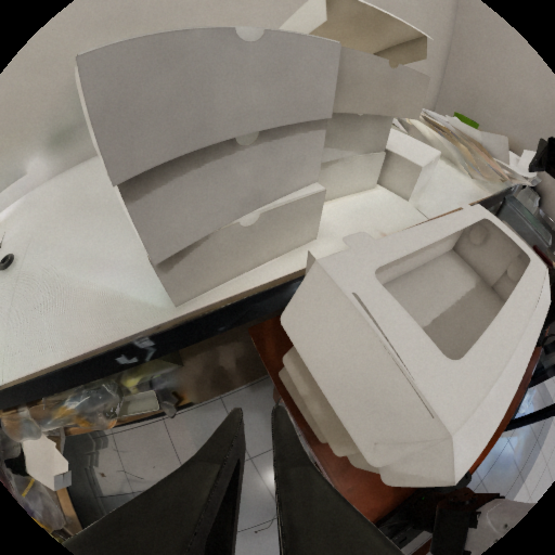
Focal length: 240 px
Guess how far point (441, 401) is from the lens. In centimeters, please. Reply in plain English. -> The depth of point (441, 401) is 7.6 cm.
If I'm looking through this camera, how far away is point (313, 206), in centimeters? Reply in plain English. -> Along the camera's viewing axis, point (313, 206) is 21.0 cm out.
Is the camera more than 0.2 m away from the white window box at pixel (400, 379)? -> no
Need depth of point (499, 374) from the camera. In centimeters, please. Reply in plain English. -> Point (499, 374) sits 7.8 cm from the camera.
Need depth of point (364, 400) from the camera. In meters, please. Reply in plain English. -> The distance from the camera to point (364, 400) is 0.102 m.
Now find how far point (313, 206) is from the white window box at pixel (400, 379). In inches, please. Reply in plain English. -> The distance separating the white window box at pixel (400, 379) and point (313, 206) is roughly 6.5 in.
